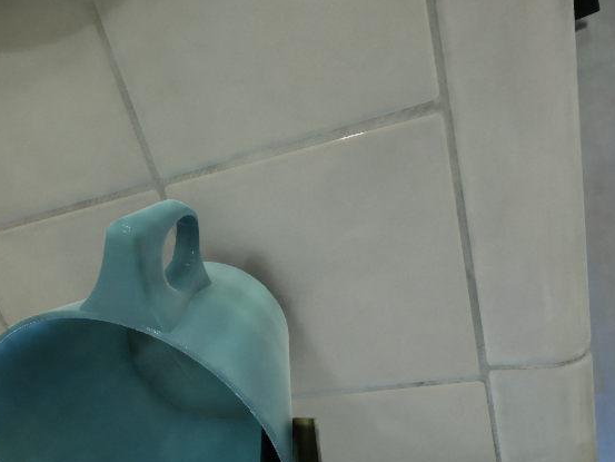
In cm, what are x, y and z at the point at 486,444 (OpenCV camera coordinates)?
(7.9, 9.6, 19.0)

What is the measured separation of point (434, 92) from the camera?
145 millimetres

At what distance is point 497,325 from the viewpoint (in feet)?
0.555

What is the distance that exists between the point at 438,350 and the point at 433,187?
2.73 inches

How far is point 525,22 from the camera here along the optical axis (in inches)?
5.27

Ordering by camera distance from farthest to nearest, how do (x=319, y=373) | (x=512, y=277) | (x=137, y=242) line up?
(x=319, y=373)
(x=512, y=277)
(x=137, y=242)

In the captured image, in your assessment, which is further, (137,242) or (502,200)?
(502,200)

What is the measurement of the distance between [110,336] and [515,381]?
0.164m

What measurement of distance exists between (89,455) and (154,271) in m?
0.095

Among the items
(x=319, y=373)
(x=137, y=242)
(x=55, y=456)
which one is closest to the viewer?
(x=137, y=242)

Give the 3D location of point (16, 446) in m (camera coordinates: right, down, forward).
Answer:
(-0.093, 0.069, 0.121)

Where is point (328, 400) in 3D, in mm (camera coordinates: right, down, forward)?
(9, 79, 191)

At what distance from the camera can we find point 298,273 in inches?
6.77

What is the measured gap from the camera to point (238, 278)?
14.9 cm

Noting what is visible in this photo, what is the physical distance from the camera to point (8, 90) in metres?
0.159

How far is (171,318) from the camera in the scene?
94 millimetres

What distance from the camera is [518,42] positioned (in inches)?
5.34

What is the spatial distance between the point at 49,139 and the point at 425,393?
0.194 metres

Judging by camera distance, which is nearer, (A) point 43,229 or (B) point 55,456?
(B) point 55,456

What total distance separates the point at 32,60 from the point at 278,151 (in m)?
0.103

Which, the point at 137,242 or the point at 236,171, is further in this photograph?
the point at 236,171

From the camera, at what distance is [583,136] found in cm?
99.9

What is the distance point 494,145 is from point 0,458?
0.188 metres
